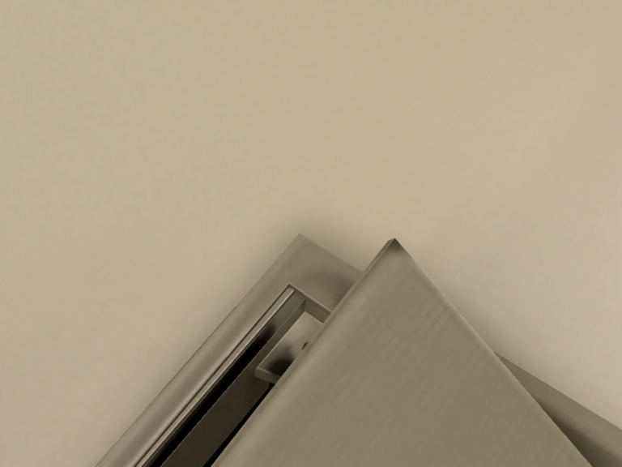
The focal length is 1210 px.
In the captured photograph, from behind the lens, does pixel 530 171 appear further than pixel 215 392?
Yes

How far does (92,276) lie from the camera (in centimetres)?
32.4

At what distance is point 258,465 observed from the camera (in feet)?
0.807

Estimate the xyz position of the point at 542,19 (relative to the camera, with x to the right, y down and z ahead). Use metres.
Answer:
(0.074, -0.068, 0.387)

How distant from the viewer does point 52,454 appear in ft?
0.975

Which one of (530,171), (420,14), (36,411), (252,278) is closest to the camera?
(36,411)

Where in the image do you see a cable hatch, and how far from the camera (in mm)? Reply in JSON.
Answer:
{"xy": [240, 393], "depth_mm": 325}

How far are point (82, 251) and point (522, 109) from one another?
0.455ft

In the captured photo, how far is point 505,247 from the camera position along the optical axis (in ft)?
1.116

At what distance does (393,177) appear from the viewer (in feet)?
1.147

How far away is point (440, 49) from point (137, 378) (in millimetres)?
144

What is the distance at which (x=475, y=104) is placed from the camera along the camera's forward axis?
1.202 ft

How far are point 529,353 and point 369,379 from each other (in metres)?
0.076

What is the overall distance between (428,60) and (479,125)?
0.028 m

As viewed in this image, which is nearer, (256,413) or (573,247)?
(256,413)

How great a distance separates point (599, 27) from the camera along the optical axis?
0.388m

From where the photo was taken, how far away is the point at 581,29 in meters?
0.386

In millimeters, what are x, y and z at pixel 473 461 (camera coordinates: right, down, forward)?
(36, 51, 272)
